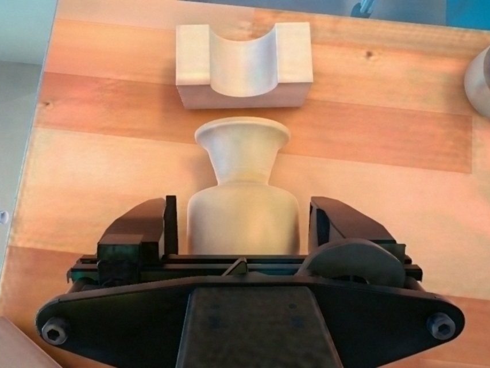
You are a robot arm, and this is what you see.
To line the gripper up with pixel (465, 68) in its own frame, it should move 0.117 metres right and 0.065 metres up.
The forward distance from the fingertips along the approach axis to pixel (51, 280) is 0.020 metres.
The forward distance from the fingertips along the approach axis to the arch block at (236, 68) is 0.046 metres.
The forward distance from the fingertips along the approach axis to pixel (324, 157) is 0.044 metres.
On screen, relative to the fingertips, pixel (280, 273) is lower.
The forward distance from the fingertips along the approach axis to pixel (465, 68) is 0.063 metres.
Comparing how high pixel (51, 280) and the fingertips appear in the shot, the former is lower.
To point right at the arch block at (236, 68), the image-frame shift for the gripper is up.
